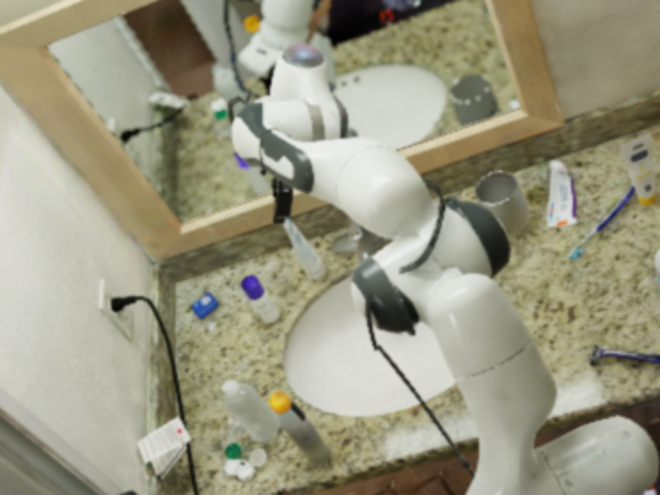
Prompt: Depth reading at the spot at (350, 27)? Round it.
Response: 6 ft.

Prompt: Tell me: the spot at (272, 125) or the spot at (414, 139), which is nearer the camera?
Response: The spot at (272, 125).

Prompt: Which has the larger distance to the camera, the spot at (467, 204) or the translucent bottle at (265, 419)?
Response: The translucent bottle at (265, 419).

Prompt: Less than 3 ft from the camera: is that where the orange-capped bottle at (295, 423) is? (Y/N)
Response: N.

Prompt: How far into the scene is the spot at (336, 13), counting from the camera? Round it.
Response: 6 ft.

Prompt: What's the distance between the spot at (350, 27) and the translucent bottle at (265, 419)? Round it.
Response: 2 ft.

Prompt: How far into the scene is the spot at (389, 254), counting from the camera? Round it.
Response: 4 ft.

